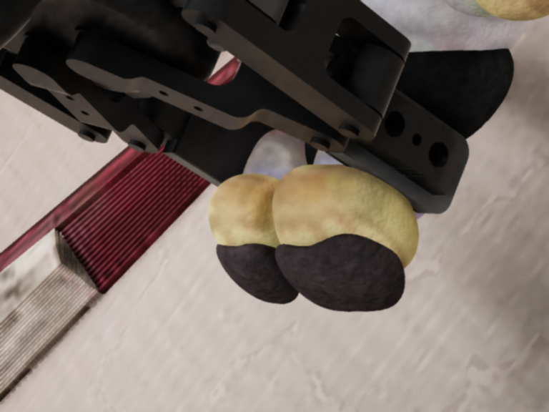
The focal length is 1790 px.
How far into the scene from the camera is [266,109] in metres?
0.423

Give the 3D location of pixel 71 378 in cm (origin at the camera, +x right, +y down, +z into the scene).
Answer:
(-8.0, 6.8, 71.0)

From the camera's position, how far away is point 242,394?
62.0cm

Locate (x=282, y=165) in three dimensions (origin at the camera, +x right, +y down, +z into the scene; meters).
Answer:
(0.002, -0.011, 0.489)

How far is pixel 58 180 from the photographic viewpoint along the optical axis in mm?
796

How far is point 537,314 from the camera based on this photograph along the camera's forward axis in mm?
530

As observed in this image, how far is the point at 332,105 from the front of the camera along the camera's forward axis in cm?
40.2

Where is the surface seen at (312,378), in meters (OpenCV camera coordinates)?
(0.012, 0.057, 0.596)

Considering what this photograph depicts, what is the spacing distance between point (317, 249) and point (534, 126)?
5.92 inches

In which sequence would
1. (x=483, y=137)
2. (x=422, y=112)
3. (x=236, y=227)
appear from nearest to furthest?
1. (x=422, y=112)
2. (x=236, y=227)
3. (x=483, y=137)

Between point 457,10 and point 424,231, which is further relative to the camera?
point 424,231

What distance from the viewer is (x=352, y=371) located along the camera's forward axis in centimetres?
58.2

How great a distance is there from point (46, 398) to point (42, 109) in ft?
0.788

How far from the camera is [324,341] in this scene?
600 mm

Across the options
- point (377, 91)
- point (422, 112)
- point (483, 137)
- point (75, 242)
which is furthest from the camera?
point (75, 242)

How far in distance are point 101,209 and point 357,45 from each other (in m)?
0.318

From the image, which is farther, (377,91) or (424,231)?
(424,231)

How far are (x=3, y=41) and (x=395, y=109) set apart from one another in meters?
0.098

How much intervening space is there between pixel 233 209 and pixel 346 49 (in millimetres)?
64

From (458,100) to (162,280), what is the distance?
0.848 ft

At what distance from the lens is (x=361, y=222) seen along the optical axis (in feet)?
1.438

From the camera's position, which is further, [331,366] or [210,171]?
[331,366]

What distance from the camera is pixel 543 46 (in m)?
0.586
